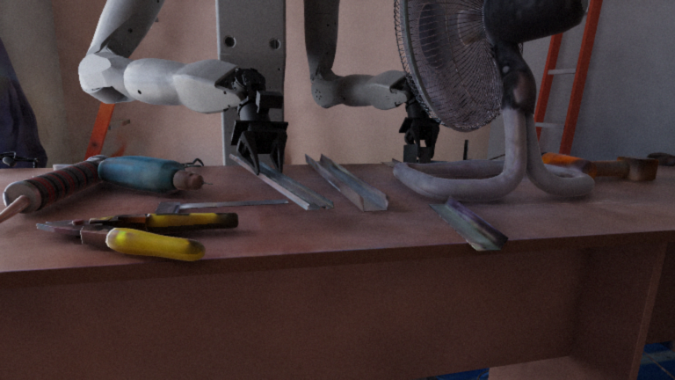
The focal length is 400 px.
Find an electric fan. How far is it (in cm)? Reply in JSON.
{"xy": [453, 91], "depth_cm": 76.7}
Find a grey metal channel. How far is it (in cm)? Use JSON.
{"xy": [292, 189], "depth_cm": 62.5}
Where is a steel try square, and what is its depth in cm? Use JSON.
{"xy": [166, 209], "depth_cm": 60.2}
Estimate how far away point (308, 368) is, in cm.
67.5
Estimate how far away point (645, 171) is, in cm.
94.1
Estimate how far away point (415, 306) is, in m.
0.696
